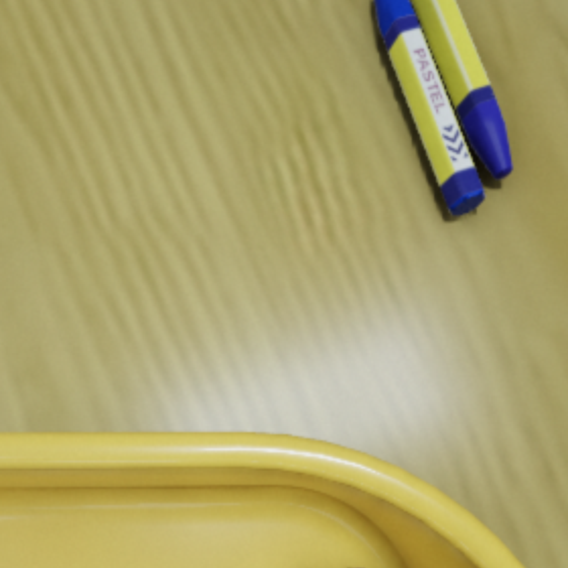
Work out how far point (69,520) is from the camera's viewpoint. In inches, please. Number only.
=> 4.2
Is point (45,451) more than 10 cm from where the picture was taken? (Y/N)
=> N
